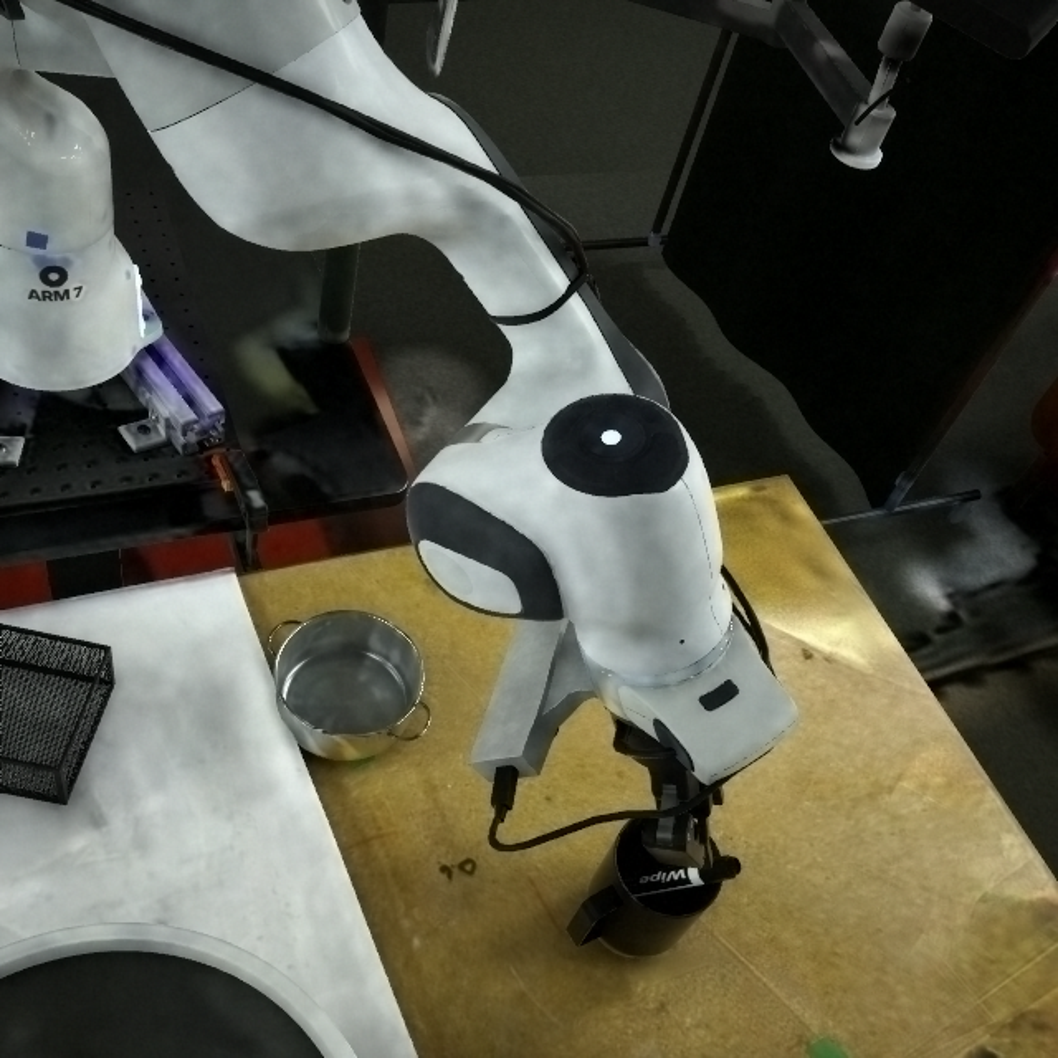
Q1. Measured side to side, is the silver bowl @ <338, 691> larger than 20 centimeters?
A1. Nope

Q2. Let me check the distance from the black mesh box @ <60, 787> to the silver bowl @ <338, 691>. No need to be exact.
A2. ~23 centimeters

Q3. Which is the closer of the two, the black mesh box @ <60, 787> or the silver bowl @ <338, 691>?
A3. The black mesh box

